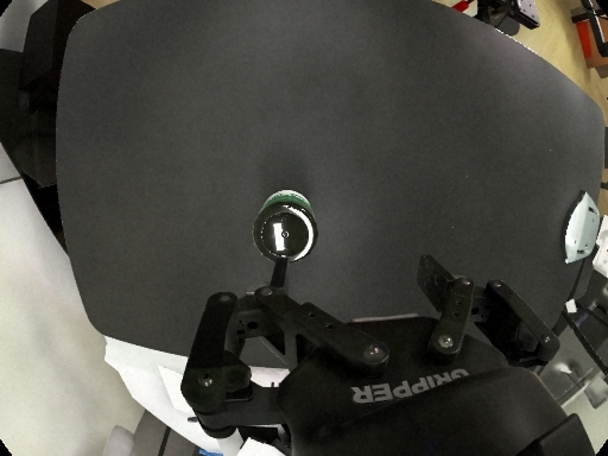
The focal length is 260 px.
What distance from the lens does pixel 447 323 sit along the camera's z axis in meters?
0.08

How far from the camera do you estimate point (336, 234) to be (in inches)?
14.46

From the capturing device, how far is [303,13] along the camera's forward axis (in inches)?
10.60

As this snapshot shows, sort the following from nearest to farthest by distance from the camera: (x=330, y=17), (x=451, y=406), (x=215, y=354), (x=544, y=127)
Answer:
(x=451, y=406) → (x=215, y=354) → (x=330, y=17) → (x=544, y=127)

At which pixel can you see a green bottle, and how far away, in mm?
(284,208), 235 mm

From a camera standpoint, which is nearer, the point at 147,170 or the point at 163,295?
the point at 147,170

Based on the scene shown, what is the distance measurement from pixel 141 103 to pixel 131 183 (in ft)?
0.41

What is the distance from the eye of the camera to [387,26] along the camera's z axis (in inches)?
10.84

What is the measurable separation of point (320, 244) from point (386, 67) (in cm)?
27.6

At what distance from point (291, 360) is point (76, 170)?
1.592 feet

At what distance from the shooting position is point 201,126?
1.034ft

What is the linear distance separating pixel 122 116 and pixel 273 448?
0.63m

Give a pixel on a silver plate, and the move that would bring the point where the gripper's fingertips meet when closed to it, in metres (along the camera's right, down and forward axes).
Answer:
[583,221], offset (0.664, -0.039, 0.188)

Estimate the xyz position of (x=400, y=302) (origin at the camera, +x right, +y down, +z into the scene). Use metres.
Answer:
(0.168, 0.129, 0.408)

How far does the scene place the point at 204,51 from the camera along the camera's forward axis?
0.28 metres

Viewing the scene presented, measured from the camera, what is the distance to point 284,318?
3.63 inches

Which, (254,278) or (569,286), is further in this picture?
(569,286)

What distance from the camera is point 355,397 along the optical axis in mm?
59

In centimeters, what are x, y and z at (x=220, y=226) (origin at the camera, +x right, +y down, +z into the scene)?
(-12.2, -0.3, 35.9)
